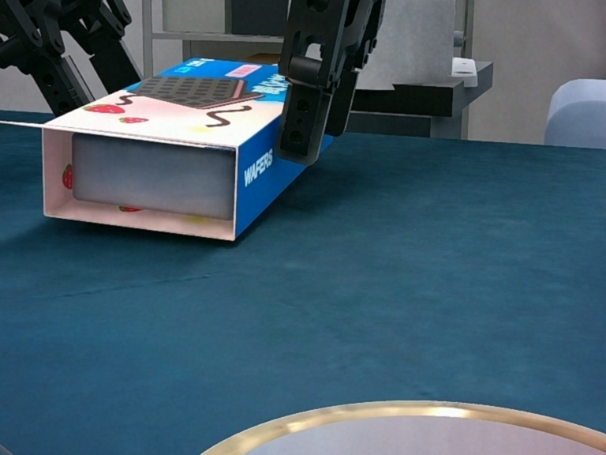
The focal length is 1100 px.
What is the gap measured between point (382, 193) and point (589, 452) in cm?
42.4

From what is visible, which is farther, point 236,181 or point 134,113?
point 134,113

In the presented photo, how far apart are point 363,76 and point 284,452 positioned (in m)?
0.726

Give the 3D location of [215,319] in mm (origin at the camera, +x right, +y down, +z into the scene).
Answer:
(-33, 34, 410)

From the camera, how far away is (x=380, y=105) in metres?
0.909

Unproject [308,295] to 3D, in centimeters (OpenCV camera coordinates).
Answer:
(0.2, 2.7, 43.9)

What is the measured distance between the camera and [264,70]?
2.197 ft

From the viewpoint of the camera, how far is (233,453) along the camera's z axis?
0.187 metres

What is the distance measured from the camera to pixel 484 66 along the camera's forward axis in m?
1.032

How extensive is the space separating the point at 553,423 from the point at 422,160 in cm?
51.3

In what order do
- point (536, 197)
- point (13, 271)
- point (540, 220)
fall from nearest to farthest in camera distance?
point (13, 271) < point (540, 220) < point (536, 197)

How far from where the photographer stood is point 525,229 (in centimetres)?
54.3

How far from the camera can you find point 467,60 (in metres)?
1.060

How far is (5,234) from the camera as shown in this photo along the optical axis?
522 mm

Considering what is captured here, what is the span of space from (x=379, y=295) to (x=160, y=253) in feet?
0.360

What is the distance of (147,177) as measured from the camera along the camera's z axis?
1.712 ft

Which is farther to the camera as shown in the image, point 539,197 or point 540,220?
point 539,197

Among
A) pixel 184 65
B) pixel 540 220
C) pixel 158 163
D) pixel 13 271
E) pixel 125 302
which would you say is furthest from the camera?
pixel 184 65

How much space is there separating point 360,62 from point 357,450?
1.360ft

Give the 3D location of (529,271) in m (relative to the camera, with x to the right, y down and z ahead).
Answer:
(0.098, 0.019, 0.474)

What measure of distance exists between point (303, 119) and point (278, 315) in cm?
14.6

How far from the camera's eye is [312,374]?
0.360 meters

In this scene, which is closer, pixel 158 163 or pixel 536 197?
pixel 158 163
